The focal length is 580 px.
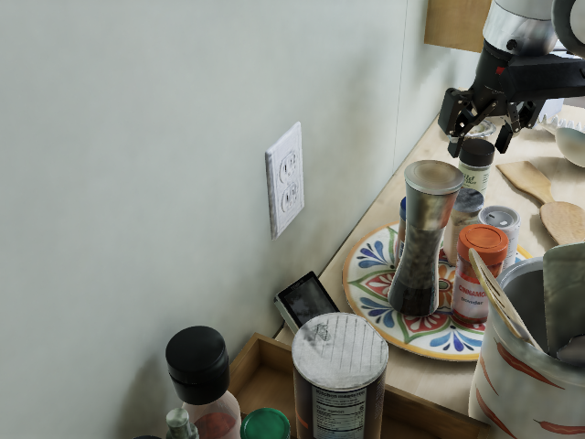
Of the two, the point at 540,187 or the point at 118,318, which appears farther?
the point at 540,187

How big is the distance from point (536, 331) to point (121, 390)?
0.419 metres

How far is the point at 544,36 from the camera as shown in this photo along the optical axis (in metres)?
0.675

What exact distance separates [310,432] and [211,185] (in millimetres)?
244

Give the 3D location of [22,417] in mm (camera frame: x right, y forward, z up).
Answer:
(-177, 381, -130)

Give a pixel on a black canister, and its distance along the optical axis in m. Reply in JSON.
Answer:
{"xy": [355, 401], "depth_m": 0.491}

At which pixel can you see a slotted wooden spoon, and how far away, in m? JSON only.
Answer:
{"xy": [485, 274], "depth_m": 0.461}

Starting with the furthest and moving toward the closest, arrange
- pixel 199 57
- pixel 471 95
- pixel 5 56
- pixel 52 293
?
pixel 471 95
pixel 199 57
pixel 52 293
pixel 5 56

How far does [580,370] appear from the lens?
1.476 feet

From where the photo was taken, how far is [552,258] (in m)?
0.398

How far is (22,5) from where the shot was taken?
0.301m

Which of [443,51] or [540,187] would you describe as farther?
[443,51]

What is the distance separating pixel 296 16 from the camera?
0.555 metres

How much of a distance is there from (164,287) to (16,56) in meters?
0.233

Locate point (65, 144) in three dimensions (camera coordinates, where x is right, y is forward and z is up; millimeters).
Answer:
(-137, 350, 45)

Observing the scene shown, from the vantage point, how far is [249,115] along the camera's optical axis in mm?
528

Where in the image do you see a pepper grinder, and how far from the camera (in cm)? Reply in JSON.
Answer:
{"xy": [419, 262], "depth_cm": 68.6}

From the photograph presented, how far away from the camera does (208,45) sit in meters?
0.448

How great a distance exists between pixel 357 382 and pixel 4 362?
0.268 m

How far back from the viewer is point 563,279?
0.410 m
